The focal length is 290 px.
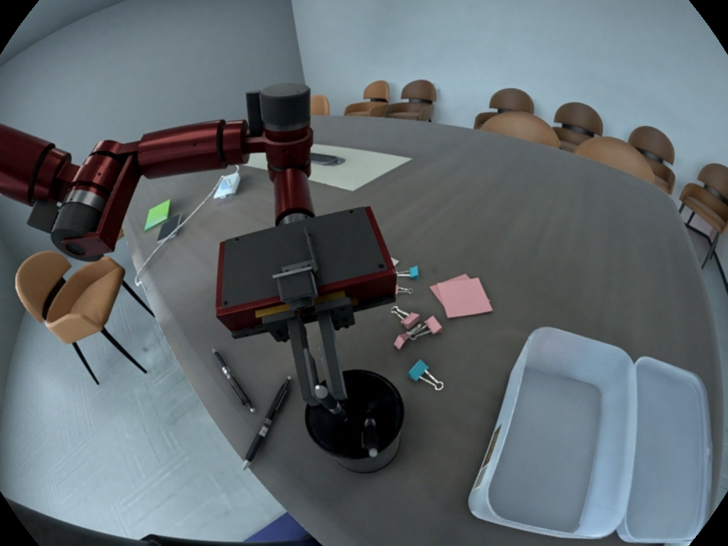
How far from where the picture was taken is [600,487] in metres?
0.18

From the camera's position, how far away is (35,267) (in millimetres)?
877

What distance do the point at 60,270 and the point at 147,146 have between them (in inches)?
67.86

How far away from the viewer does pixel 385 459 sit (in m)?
0.25

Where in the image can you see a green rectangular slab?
(160, 210)

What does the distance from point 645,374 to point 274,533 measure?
1.11 meters

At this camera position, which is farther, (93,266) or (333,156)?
(93,266)

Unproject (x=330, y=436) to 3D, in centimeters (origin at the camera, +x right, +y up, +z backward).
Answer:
(-3.8, -18.8, -29.8)

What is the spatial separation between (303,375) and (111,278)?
169.8cm

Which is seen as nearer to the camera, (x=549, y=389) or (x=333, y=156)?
(x=549, y=389)

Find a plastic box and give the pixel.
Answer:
(581, 396)

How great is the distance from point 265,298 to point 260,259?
4.2 centimetres

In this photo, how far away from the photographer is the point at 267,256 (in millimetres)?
243

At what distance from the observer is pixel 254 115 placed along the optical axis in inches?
11.16

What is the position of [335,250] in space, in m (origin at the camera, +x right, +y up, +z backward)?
(-0.023, 0.019, -0.242)

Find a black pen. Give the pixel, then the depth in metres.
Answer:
[335, 406], 0.207 metres

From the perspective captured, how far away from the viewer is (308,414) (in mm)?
239

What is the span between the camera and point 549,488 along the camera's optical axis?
0.21 m

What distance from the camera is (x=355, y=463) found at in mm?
232

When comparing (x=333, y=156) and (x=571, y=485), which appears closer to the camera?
(x=571, y=485)
